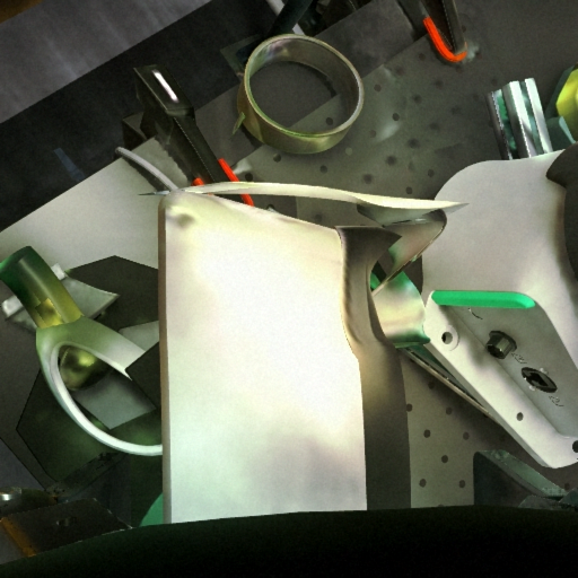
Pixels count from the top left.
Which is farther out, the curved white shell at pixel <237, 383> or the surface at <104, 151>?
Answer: surface at <104, 151>
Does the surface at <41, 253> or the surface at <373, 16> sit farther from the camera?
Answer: surface at <373, 16>
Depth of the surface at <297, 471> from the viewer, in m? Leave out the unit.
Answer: 0.139
